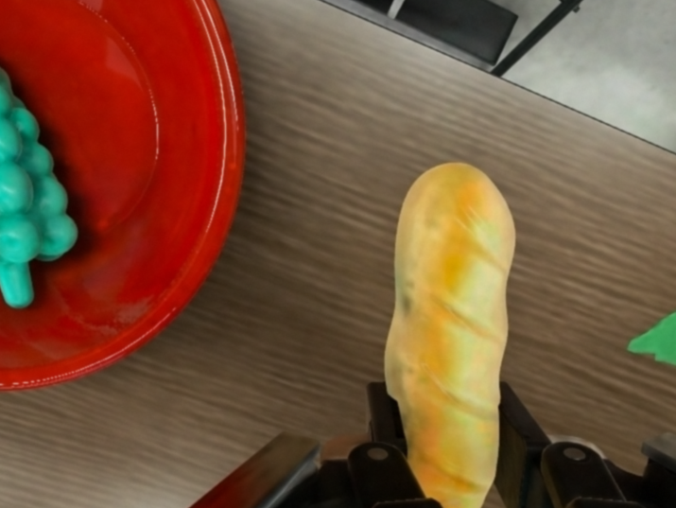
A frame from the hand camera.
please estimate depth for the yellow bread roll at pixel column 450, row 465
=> roughly 147 mm
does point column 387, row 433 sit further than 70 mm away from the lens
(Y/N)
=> Y
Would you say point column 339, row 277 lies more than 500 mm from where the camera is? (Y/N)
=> N
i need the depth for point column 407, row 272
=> roughly 143 mm
